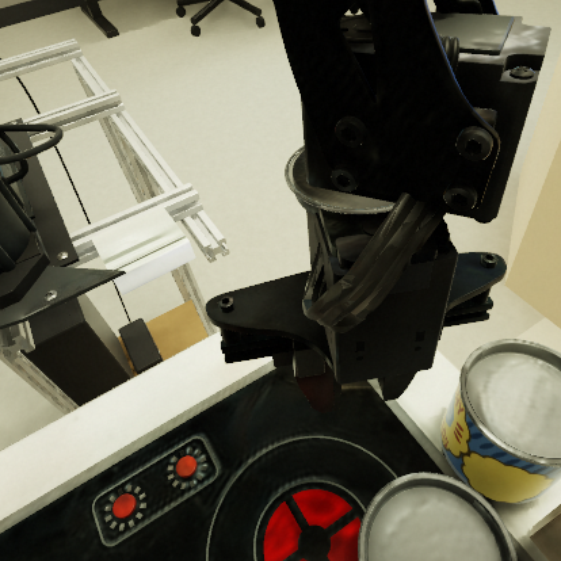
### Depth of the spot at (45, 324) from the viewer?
Depth: 31.1in.

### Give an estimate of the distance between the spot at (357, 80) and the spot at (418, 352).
About 2.8in.

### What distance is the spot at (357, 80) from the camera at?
Close to 3.2in.

